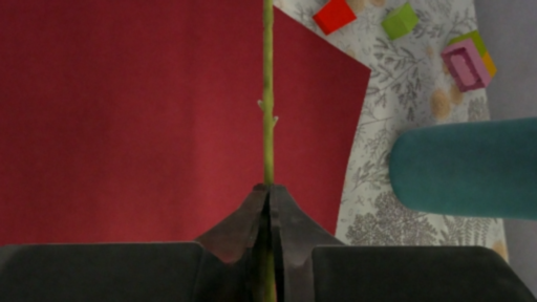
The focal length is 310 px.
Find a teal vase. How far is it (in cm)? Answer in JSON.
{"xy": [474, 169], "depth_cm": 26.5}
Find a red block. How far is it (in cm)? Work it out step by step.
Pixel: (335, 16)
Endpoints: (325, 4), (341, 27)
Size in pixels = √((341 - 325)² + (27 - 4)²) = 28 px
Physical size ≈ 2.7 cm
Depth = focal length · physical size / size in pixels = 310 · 2.7 / 28 = 29.9 cm
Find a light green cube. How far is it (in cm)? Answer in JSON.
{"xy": [392, 22], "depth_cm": 34.2}
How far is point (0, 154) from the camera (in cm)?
18.5
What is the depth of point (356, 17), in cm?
32.4
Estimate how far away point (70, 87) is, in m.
0.205
